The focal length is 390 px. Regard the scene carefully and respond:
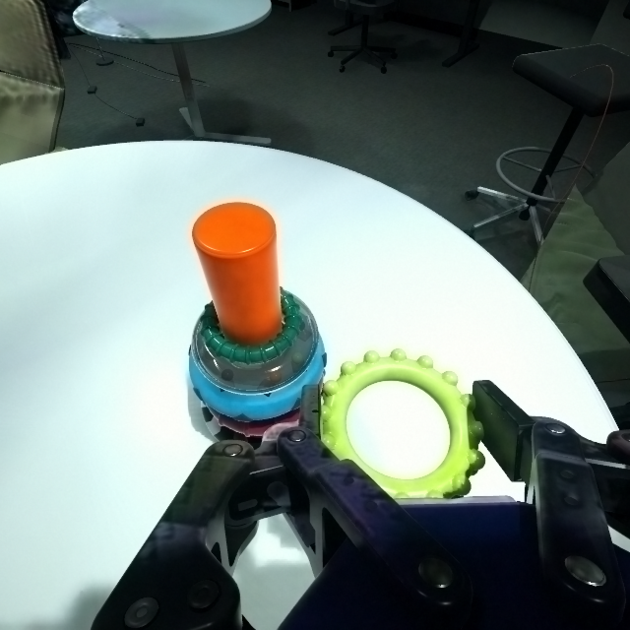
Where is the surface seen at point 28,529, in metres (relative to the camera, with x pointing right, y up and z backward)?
(-0.203, -0.152, -0.279)

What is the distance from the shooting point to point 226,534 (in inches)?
4.36

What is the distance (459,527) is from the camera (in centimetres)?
8.5

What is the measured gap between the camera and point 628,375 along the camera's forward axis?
1.036m

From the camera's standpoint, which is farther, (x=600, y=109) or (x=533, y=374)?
(x=600, y=109)

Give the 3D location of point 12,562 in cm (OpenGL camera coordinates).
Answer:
(-20.5, -16.8, -26.6)

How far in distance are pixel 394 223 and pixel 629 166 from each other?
1.445m

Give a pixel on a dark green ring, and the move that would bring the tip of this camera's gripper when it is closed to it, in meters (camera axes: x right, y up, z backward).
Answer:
(247, 352), offset (-0.072, 0.013, -0.060)

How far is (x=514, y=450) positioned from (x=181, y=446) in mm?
263

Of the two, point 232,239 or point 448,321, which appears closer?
point 232,239

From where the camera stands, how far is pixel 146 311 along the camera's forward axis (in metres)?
0.399

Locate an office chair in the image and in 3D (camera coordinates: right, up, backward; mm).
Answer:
(595,97), at (979, 759, -1374)

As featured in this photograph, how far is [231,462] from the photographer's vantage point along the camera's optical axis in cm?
10.6

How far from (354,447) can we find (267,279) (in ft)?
0.593

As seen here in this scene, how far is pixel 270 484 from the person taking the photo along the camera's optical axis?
0.112 m

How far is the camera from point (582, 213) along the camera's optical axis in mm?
1489

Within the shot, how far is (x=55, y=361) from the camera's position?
1.188 ft

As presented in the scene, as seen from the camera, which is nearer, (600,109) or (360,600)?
(360,600)

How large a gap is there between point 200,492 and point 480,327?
0.357 meters
